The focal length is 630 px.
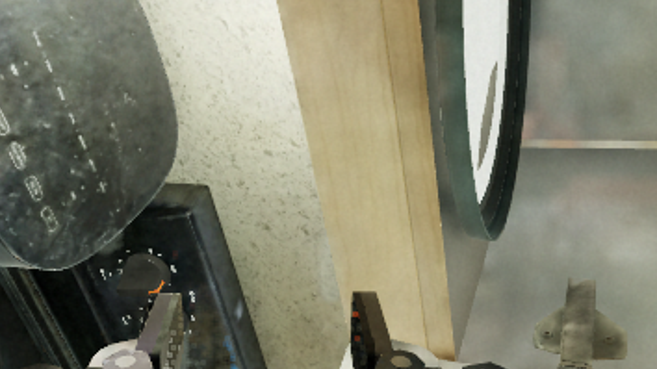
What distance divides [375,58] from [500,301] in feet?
0.70

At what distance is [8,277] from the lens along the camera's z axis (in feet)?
2.49

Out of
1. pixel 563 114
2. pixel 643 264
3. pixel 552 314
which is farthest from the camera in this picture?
pixel 563 114

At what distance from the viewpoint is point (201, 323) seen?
72.7 centimetres

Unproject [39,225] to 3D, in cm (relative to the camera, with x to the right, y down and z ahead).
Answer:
(-25.1, 3.5, 52.7)

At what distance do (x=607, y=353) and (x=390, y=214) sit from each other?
0.16m

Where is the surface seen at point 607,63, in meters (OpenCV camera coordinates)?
(0.229, -0.099, 0.540)

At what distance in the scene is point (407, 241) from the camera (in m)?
0.35

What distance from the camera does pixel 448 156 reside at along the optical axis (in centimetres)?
30.1

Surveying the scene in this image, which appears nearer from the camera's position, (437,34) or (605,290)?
(437,34)

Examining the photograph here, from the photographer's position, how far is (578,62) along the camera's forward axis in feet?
1.79

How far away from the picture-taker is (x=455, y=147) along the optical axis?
296mm

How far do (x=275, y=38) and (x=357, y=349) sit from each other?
0.49 meters

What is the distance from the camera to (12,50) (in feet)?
1.62

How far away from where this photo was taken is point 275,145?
69.7 cm

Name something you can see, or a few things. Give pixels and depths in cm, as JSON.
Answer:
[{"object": "black air fryer", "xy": [17, 171], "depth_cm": 50.3}, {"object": "dark-rimmed disc", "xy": [466, 13], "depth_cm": 36.1}]

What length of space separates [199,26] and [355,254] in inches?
15.02

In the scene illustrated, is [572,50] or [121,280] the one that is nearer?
[572,50]
